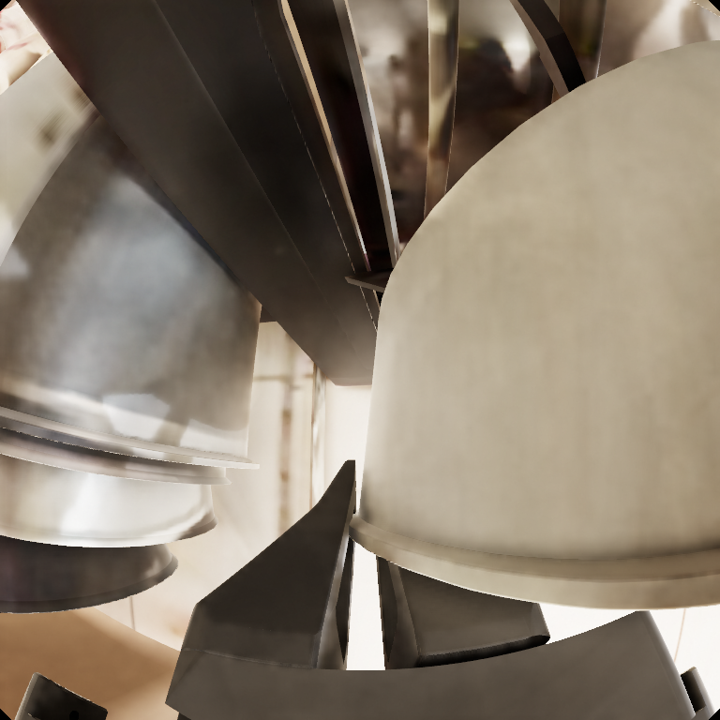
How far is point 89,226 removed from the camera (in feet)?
0.298

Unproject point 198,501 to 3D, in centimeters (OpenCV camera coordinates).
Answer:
(-9.2, 8.1, 17.1)

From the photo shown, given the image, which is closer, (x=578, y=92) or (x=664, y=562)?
(x=664, y=562)

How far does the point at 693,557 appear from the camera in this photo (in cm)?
1.5

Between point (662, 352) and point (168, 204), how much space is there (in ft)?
0.529

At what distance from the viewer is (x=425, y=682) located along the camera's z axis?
2.8cm

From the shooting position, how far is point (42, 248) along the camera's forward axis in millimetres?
76

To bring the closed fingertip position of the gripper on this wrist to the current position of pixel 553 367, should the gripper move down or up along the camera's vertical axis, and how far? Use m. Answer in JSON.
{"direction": "up", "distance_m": 0.037}

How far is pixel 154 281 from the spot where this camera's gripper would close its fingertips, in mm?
106

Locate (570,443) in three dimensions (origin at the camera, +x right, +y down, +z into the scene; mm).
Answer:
(21, 9, 30)

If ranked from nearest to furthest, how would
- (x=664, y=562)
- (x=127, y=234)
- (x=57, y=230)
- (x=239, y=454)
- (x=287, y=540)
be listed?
(x=664, y=562) → (x=287, y=540) → (x=57, y=230) → (x=127, y=234) → (x=239, y=454)

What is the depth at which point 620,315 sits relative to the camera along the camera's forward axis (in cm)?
2.8

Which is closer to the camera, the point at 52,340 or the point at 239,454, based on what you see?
the point at 52,340

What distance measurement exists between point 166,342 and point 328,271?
78mm

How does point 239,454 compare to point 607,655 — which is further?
point 239,454

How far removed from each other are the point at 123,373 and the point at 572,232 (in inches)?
5.03

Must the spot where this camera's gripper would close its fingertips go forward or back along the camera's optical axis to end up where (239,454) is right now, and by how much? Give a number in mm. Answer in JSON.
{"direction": "forward", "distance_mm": 65}

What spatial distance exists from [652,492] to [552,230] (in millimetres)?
34

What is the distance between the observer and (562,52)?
0.044 meters

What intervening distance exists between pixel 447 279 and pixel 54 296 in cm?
11.6

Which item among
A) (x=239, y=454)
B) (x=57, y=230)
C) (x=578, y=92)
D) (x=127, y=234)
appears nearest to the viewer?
(x=578, y=92)

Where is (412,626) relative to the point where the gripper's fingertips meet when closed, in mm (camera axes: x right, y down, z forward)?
(6, -2, -75)

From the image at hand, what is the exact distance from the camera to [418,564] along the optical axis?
40 millimetres

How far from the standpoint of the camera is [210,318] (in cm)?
14.7

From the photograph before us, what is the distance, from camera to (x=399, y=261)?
88 mm

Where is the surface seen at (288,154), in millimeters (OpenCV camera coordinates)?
(-22, -64, 93)

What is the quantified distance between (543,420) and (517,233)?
27mm
